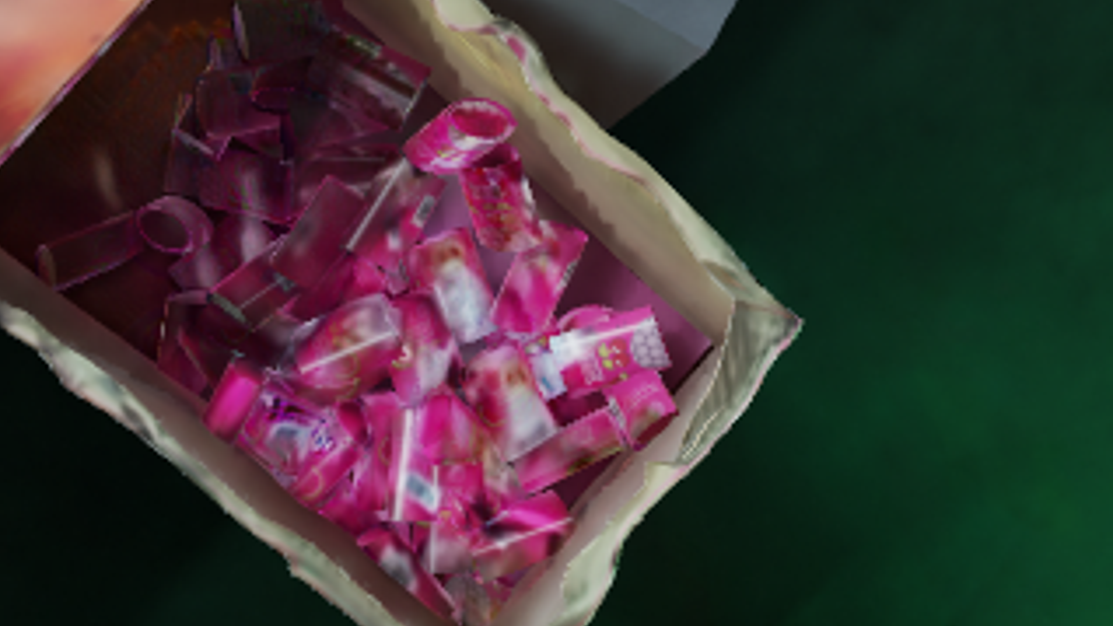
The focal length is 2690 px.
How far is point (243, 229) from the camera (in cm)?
172.2
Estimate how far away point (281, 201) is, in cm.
170.5
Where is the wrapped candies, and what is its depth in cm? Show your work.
Position in the image: (334, 361)
Endpoints: (175, 125), (604, 467)
Size in pixels = √((604 − 175)² + (467 − 125)²) = 549 px
True size ≈ 34.5 cm
Distance from the camera = focal length × true size ÷ size in pixels = 2690 × 34.5 ÷ 549 = 169.0 cm
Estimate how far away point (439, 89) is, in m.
1.70
